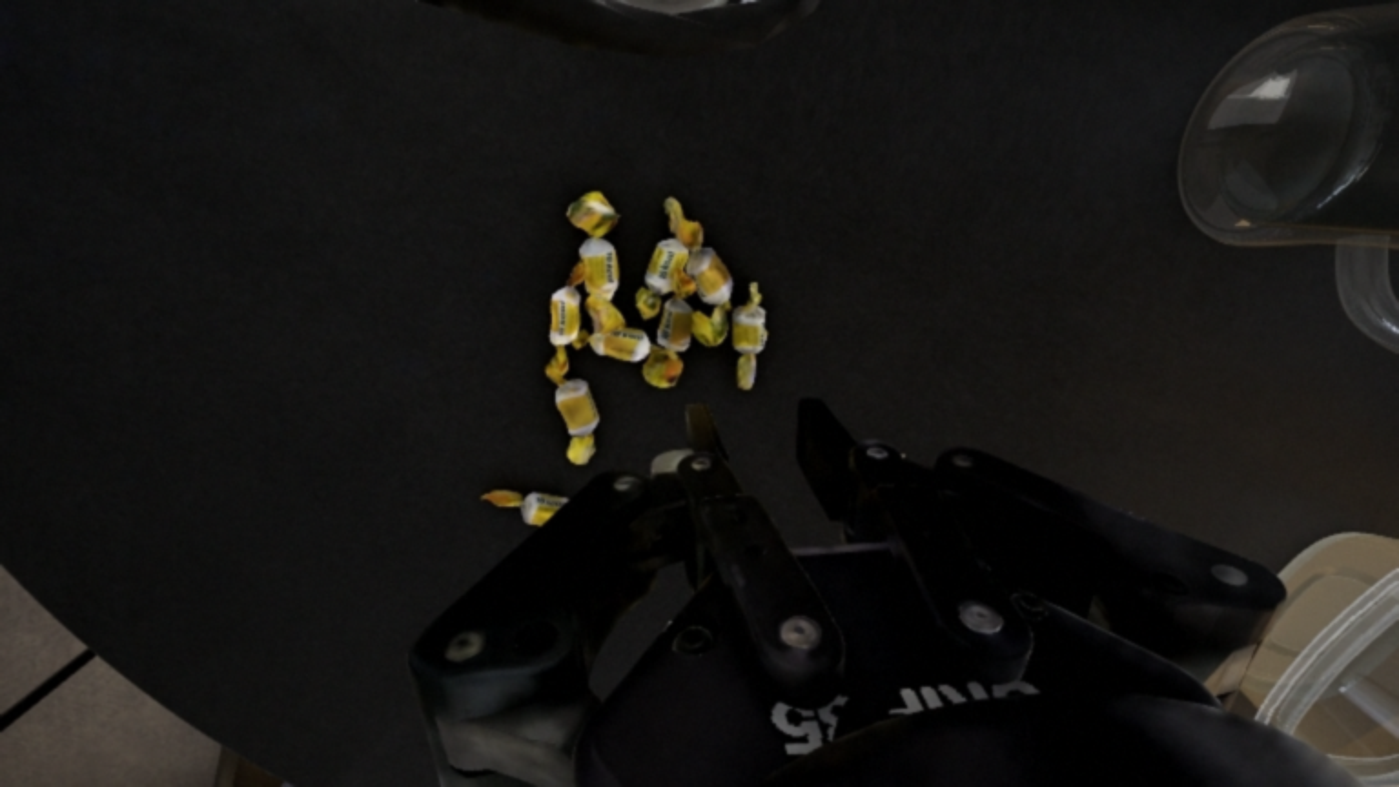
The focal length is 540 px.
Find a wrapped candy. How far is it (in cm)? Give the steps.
Location: (678, 334)
Edges: (670, 349), (689, 277)
Apparent span = sqrt((689 - 670)**2 + (349 - 277)**2) = 74 px
Actual span ~ 3.5 cm
Distance from the camera = focal length * actual span / apparent span = 540 * 3.5 / 74 = 25.5 cm
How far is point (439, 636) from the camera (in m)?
0.079
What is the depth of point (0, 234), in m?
0.215
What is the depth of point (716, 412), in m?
0.274
